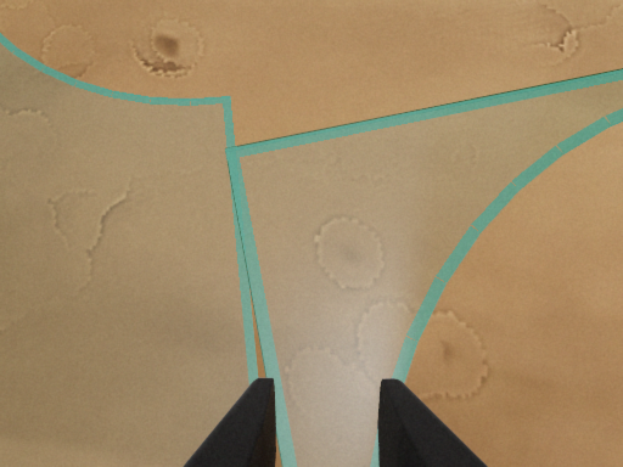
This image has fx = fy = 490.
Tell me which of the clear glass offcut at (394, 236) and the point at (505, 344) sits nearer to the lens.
That would be the clear glass offcut at (394, 236).
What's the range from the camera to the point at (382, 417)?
It's roughly 7.7 cm from the lens.
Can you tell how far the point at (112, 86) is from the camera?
14.8 cm, roughly.
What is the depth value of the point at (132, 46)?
Maybe 15.2 cm.
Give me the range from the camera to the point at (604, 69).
I'd say 14.5 cm.
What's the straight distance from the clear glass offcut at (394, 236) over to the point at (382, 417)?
Somewhere around 3.2 cm.
